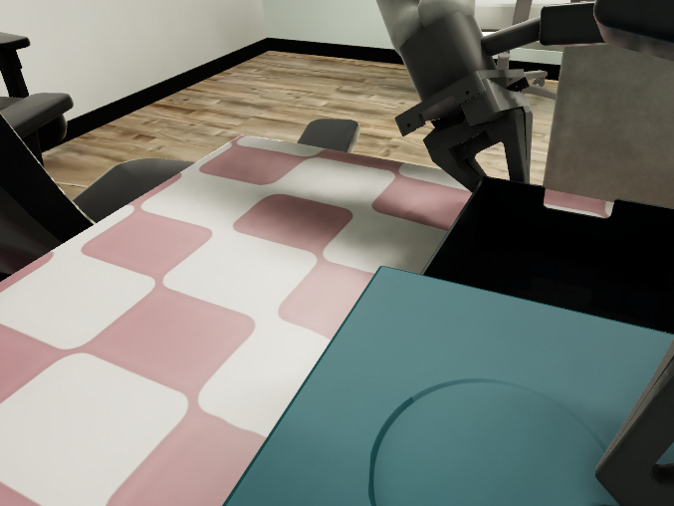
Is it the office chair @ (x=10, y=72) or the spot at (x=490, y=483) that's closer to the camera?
the spot at (x=490, y=483)
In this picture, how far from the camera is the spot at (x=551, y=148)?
about 580 mm
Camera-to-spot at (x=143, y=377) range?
about 311 mm
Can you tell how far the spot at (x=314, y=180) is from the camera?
about 486 mm
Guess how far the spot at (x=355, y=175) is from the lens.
about 488 mm
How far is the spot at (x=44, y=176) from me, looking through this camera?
about 435 mm
